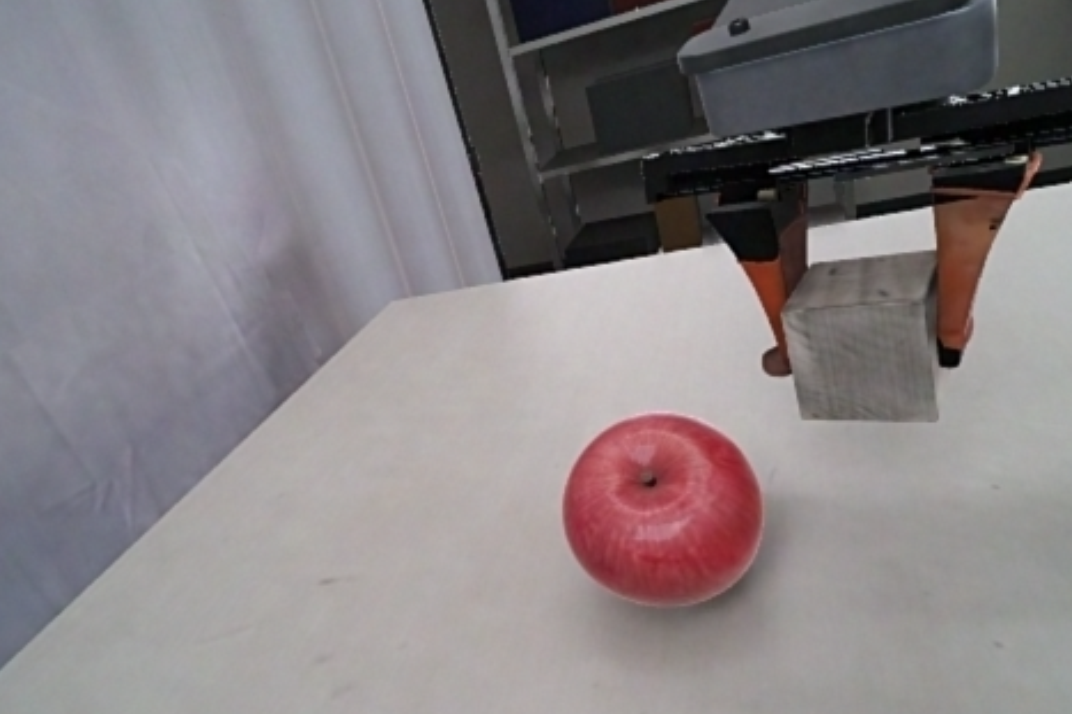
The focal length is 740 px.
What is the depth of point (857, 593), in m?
0.29
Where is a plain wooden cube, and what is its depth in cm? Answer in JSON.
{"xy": [864, 350], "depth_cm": 26.8}
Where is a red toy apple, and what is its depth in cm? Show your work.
Position in the image: (664, 490)
Edges: (562, 508), (763, 508)
Size in the image = 763 - 562 = 201 px
Physical size ~ 7.7 cm
Distance = focal length * physical size / size in the image = 740 * 7.7 / 201 = 28.3 cm
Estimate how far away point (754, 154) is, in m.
0.27
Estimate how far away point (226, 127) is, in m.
0.72
